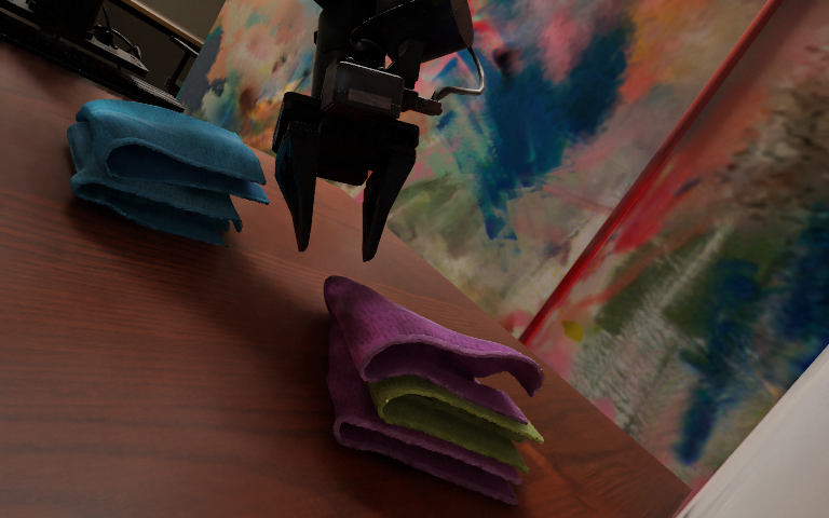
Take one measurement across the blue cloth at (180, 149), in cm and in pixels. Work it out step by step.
True size ~ 12.1 cm
Edges: (90, 134), (261, 163)
Apparent size = sqrt((261 - 90)**2 + (163 - 134)**2) = 173 px
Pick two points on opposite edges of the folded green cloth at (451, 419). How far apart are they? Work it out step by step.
True size ~ 2.7 cm
Edges: (444, 440), (459, 398)
Apparent size = sqrt((459 - 444)**2 + (440 - 398)**2) = 45 px
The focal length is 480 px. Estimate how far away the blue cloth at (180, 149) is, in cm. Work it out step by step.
Depth = focal length * true size / apparent size = 480 * 12.1 / 173 = 33.6 cm
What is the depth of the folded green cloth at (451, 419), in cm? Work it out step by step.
Depth = focal length * true size / apparent size = 480 * 2.7 / 45 = 28.8 cm
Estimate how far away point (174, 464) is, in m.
0.18
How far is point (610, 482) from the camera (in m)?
0.43
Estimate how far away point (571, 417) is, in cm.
54.2
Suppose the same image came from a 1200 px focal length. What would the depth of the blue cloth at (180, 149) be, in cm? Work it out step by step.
Depth = focal length * true size / apparent size = 1200 * 12.1 / 173 = 83.9 cm
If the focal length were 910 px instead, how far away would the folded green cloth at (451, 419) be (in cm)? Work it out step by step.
Depth = focal length * true size / apparent size = 910 * 2.7 / 45 = 54.6 cm
